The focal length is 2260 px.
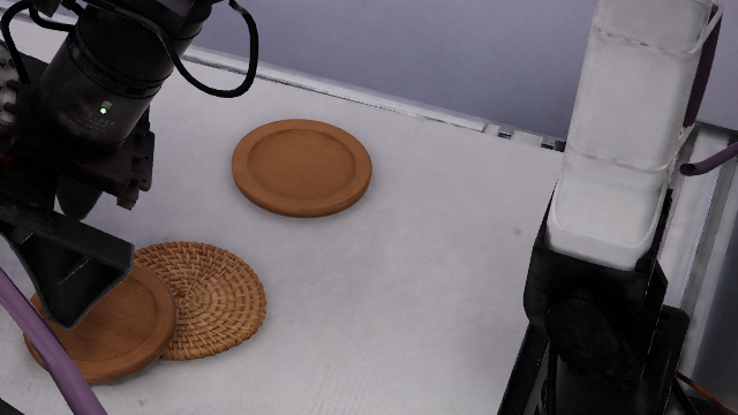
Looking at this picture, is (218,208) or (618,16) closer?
(618,16)

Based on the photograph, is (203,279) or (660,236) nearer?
(660,236)

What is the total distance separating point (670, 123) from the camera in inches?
44.27

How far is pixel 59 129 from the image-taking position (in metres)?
1.217

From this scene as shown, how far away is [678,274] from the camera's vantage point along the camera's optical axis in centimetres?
142.3

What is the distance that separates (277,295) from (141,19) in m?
0.285

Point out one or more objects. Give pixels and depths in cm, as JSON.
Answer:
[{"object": "orange brown coaster", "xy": [270, 155], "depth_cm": 147.1}]

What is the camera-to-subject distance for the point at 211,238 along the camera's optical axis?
141.6 centimetres

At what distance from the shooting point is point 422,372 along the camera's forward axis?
4.404ft

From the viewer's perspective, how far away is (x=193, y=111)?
1.507m

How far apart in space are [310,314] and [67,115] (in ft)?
0.767

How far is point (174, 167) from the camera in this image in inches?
57.61

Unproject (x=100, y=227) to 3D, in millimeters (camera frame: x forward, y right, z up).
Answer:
(1416, -168, -13)

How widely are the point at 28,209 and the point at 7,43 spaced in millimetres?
90

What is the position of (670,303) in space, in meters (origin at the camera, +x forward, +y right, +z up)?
(1.403, 0.187, -0.060)

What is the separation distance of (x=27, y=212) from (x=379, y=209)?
1.028 feet

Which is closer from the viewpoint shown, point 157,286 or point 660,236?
point 660,236

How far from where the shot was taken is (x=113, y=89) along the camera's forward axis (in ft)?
3.929
